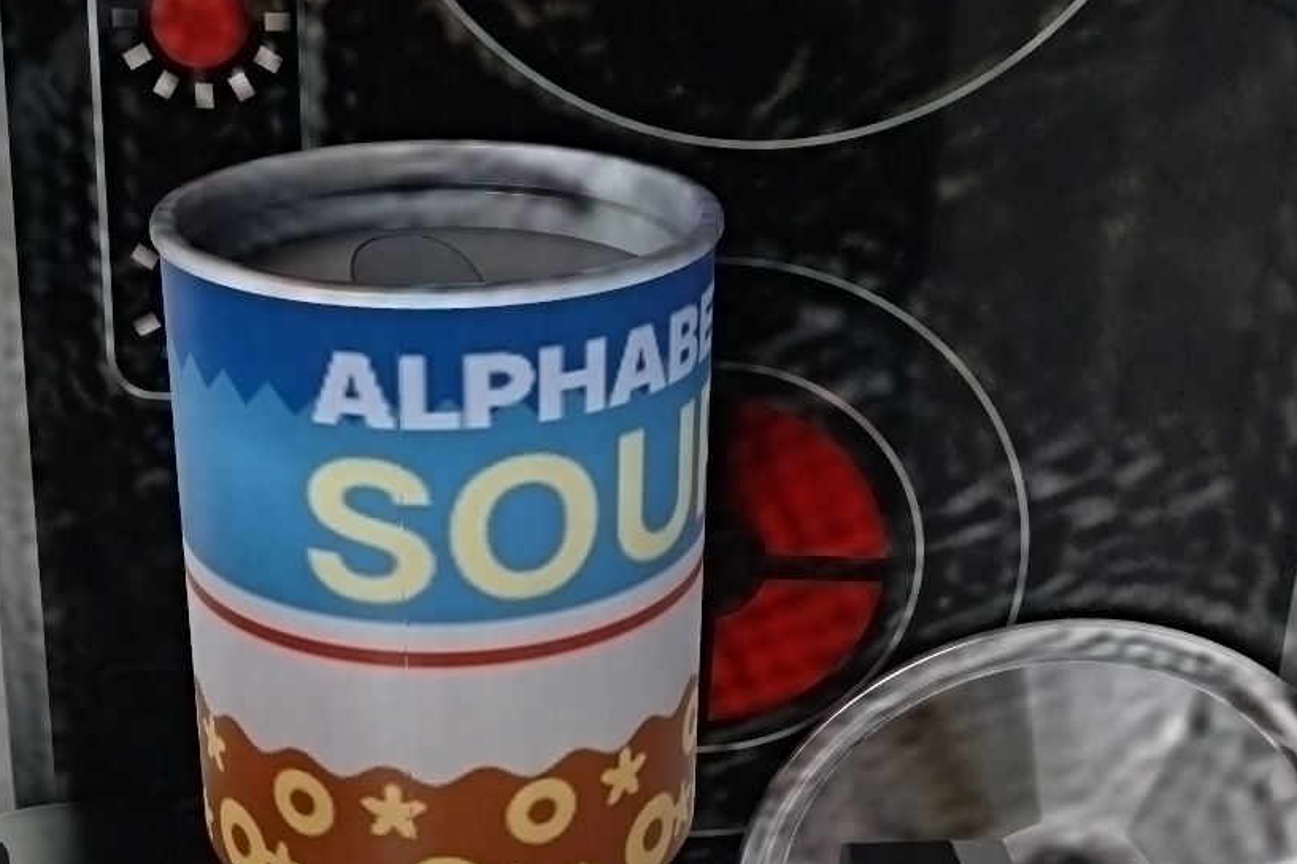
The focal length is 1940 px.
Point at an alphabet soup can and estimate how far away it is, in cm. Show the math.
Position in the image: (513, 717)
Edge pixels: (182, 540), (704, 540)
Size in the image = 704 - 182 = 522 px
Actual size ≈ 6.0 cm
Distance from the camera = focal length · actual size / size in the image = 1940 · 6.0 / 522 = 22.3 cm
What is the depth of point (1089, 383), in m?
0.268
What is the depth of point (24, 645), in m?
0.284
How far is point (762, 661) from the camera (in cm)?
28.5
